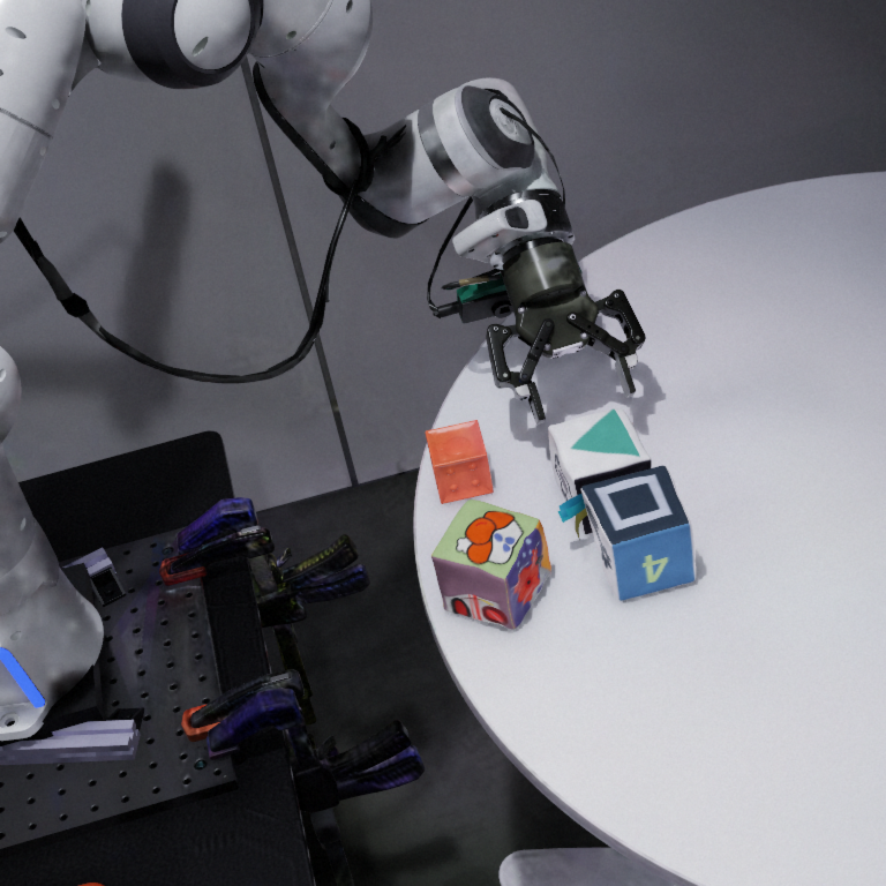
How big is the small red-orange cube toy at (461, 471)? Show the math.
True size: about 7.3 cm
Opposite edges: (451, 425), (468, 498)
Apparent size = sqrt((468 - 451)^2 + (498 - 425)^2) = 75 px
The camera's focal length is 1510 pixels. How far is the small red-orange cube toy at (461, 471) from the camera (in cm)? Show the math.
Depth = focal length * true size / apparent size = 1510 * 7.3 / 75 = 147.0 cm
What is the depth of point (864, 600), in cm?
132.1
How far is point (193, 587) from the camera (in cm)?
137.2
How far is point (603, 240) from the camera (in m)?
2.366
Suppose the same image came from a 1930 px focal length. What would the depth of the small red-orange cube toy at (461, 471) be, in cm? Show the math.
Depth = focal length * true size / apparent size = 1930 * 7.3 / 75 = 187.9 cm
